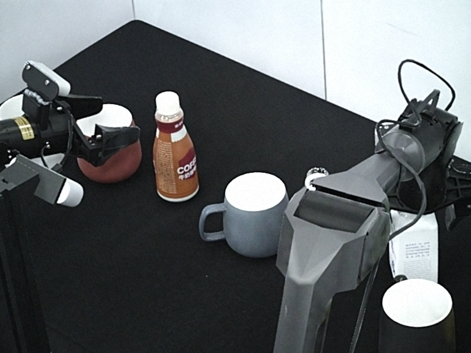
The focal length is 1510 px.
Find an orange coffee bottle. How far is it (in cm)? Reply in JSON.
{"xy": [175, 147], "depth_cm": 206.5}
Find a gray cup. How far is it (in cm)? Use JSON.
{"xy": [260, 200], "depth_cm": 205.9}
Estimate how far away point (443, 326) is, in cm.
178.4
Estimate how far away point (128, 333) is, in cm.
192.6
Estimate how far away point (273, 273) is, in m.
2.00
